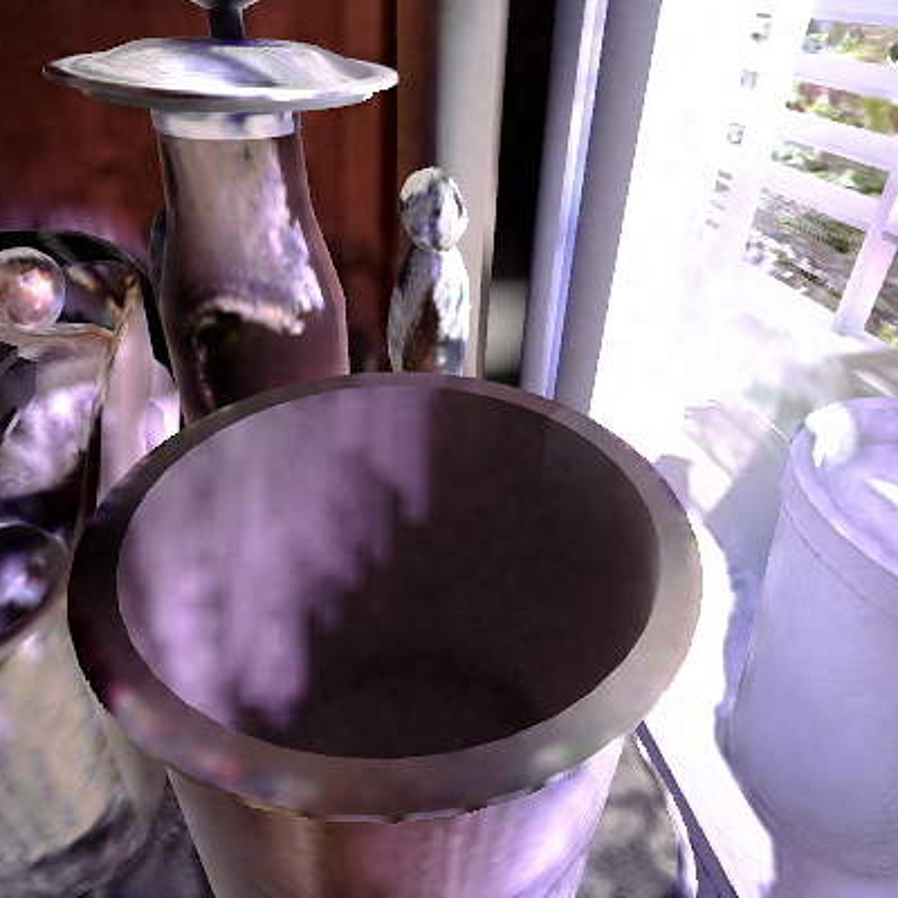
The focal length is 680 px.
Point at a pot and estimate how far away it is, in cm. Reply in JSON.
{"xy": [230, 611], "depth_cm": 28.3}
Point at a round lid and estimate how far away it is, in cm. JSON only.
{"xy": [225, 61], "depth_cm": 32.6}
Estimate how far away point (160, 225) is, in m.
0.471
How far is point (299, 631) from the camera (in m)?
0.332
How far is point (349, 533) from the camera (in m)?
0.316
